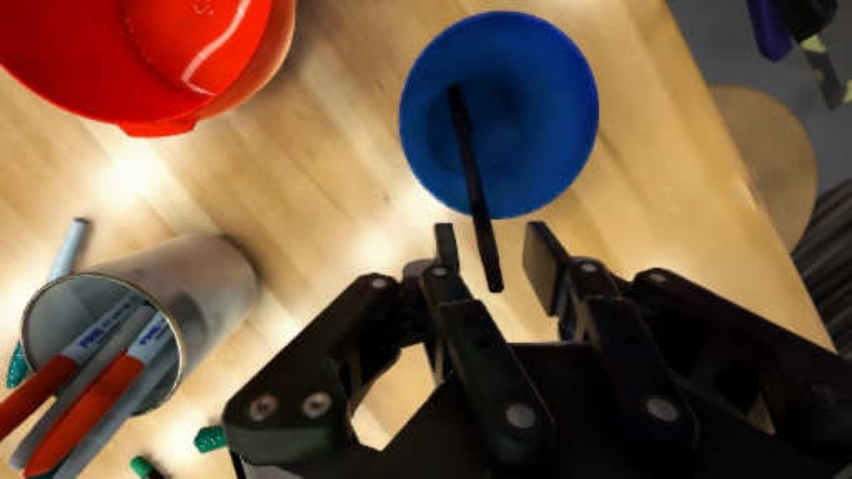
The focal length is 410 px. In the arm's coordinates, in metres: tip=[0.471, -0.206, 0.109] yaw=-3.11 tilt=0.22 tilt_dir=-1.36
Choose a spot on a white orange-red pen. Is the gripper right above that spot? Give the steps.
White orange-red pen: pixel (118, 316)
Where the gripper would land: (464, 204)
Gap right in the picture ≈ -0.193 m
Gap up in the picture ≈ -0.051 m
Picture right, in the arm's axes = (cos(yaw), sin(yaw)) = (cos(-3.11), sin(-3.11)) = (-1.000, -0.032)
Picture up, in the arm's axes = (-sin(yaw), cos(yaw)) = (0.032, -1.000)
Move = gap right · picture right + gap up · picture up = -0.193 · (-1.000, -0.032) + (-0.051) · (0.032, -1.000) = (0.191, 0.057) m
Target = tip + move = (0.471, -0.206) + (0.191, 0.057) = (0.662, -0.149) m
Length of the move = √(0.191² + 0.057²) = 0.199 m
Lined up (within 0.02 m)? 0.199 ≥ 0.02, so no
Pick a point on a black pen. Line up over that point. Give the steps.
Black pen: pixel (463, 133)
Where the gripper would land: (464, 204)
Gap right in the picture ≈ -0.007 m
Gap up in the picture ≈ 0.044 m
Picture right, in the arm's axes = (cos(yaw), sin(yaw)) = (cos(-3.11), sin(-3.11)) = (-1.000, -0.032)
Picture up, in the arm's axes = (-sin(yaw), cos(yaw)) = (0.032, -1.000)
Move = gap right · picture right + gap up · picture up = -0.007 · (-1.000, -0.032) + 0.044 · (0.032, -1.000) = (0.008, -0.044) m
Target = tip + move = (0.471, -0.206) + (0.008, -0.044) = (0.479, -0.250) m
Length of the move = √(0.008² + (-0.044)²) = 0.045 m
Lined up to begin with (within 0.02 m)? 0.045 ≥ 0.02, so no
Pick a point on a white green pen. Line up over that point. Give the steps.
White green pen: pixel (72, 243)
Where the gripper would land: (464, 204)
Gap right in the picture ≈ -0.258 m
Gap up in the picture ≈ -0.024 m
Picture right, in the arm's axes = (cos(yaw), sin(yaw)) = (cos(-3.11), sin(-3.11)) = (-1.000, -0.032)
Picture up, in the arm's axes = (-sin(yaw), cos(yaw)) = (0.032, -1.000)
Move = gap right · picture right + gap up · picture up = -0.258 · (-1.000, -0.032) + (-0.024) · (0.032, -1.000) = (0.257, 0.032) m
Target = tip + move = (0.471, -0.206) + (0.257, 0.032) = (0.728, -0.174) m
Length of the move = √(0.257² + 0.032²) = 0.259 m
Lined up to begin with (within 0.02 m)? 0.259 ≥ 0.02, so no
